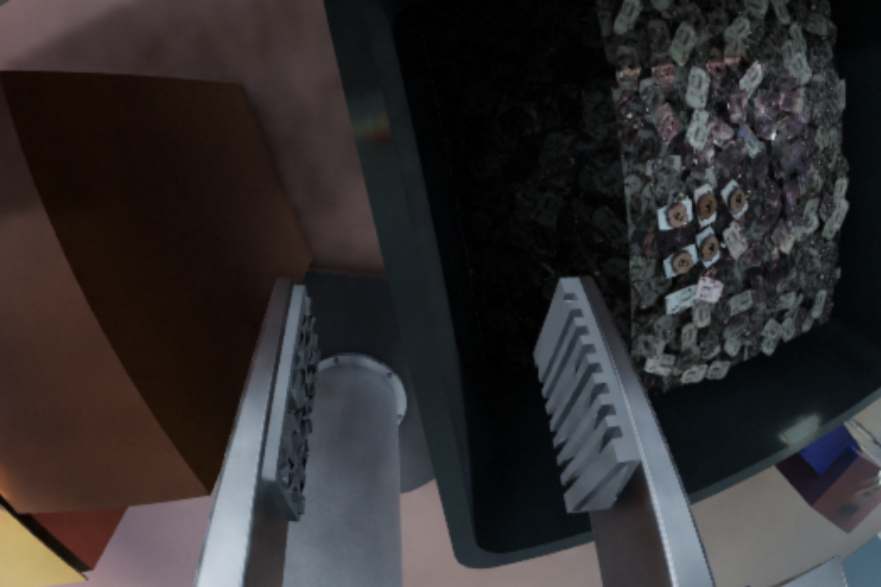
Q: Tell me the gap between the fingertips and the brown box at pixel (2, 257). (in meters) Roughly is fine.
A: 0.31
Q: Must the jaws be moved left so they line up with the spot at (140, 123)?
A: Yep.
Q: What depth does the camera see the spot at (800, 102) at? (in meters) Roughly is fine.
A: 0.28
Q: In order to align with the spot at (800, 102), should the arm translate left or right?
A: right
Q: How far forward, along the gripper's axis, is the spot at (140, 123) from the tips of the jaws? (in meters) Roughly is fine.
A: 0.30
